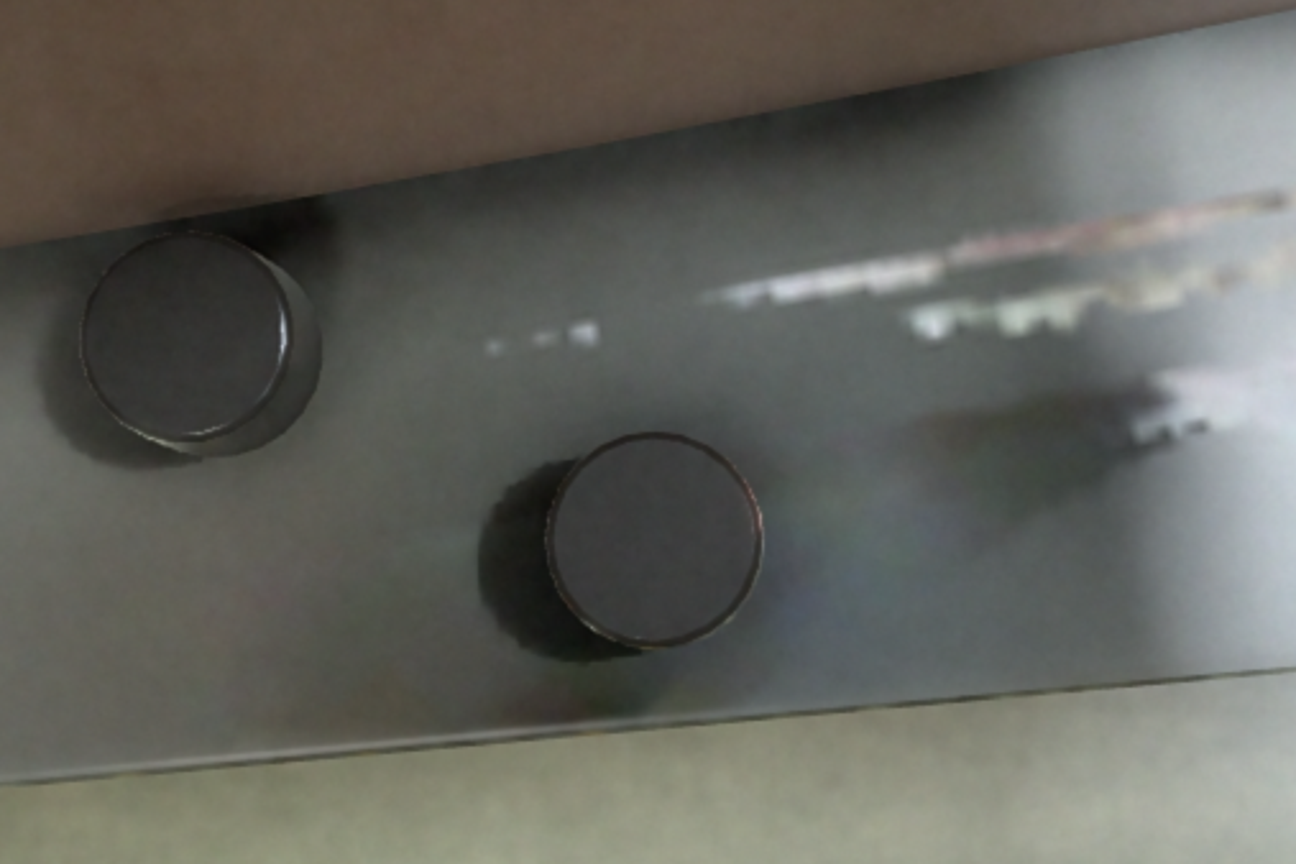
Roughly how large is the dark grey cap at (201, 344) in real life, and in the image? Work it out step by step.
Real span: about 1.9 cm
Edge pixels: (92, 290), (309, 398)
Span in the image = sqrt((309 - 92)^2 + (398 - 290)^2) = 242 px
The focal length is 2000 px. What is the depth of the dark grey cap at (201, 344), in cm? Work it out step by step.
Distance from the camera = focal length * real span / span in the image = 2000 * 1.9 / 242 = 15.7 cm
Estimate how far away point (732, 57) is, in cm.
15.0
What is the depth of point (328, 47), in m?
0.131
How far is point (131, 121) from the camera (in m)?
0.139
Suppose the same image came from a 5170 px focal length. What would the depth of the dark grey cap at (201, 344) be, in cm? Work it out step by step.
Distance from the camera = focal length * real span / span in the image = 5170 * 1.9 / 242 = 40.6 cm
